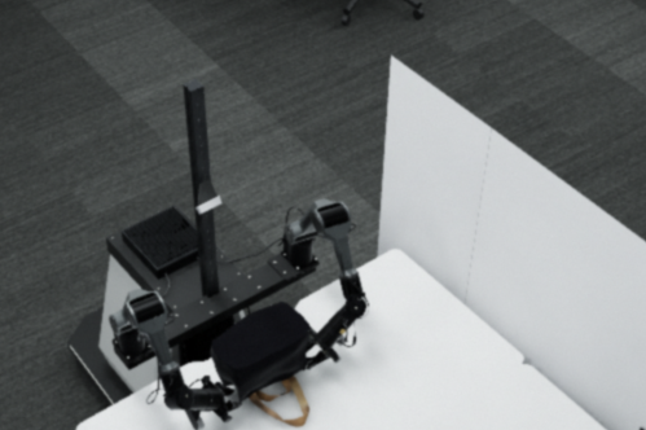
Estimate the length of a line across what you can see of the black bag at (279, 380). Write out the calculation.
Real size ≈ 34.3 cm
Edges: (247, 316), (301, 425)
Size in pixels = √((301 - 247)² + (425 - 316)²) = 122 px
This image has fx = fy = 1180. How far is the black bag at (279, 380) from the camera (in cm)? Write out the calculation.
Depth = focal length · real size / size in pixels = 1180 · 34.3 / 122 = 331.8 cm
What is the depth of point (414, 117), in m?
3.371
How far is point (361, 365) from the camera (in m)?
3.431
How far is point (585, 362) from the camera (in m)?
3.239
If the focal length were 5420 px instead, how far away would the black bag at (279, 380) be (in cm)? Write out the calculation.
Depth = focal length · real size / size in pixels = 5420 · 34.3 / 122 = 1523.8 cm
